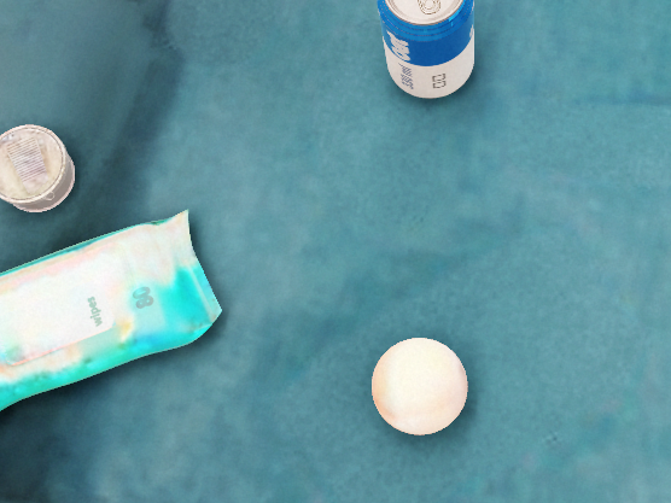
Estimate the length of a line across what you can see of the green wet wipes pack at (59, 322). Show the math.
Physical size ≈ 9.1 cm
Edge pixels: (36, 259), (80, 379)
Size in pixels = √((80 − 36)² + (379 − 259)²) = 128 px
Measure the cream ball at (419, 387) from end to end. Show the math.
Physical size ≈ 6.2 cm
Edge pixels: (419, 337), (419, 433)
Size in pixels = 433 − 337 = 96 px
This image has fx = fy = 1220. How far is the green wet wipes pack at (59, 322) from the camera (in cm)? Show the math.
Distance = focal length × physical size / size in pixels = 1220 × 9.1 / 128 = 86.7 cm
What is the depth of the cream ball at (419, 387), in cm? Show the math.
Distance = focal length × physical size / size in pixels = 1220 × 6.2 / 96 = 78.8 cm
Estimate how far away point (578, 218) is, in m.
0.88
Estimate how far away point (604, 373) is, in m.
0.84
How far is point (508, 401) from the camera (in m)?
0.84
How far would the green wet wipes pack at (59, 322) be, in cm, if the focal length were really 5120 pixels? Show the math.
Distance = focal length × physical size / size in pixels = 5120 × 9.1 / 128 = 364.0 cm
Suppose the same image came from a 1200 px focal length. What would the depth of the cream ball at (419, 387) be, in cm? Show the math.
Distance = focal length × physical size / size in pixels = 1200 × 6.2 / 96 = 77.5 cm
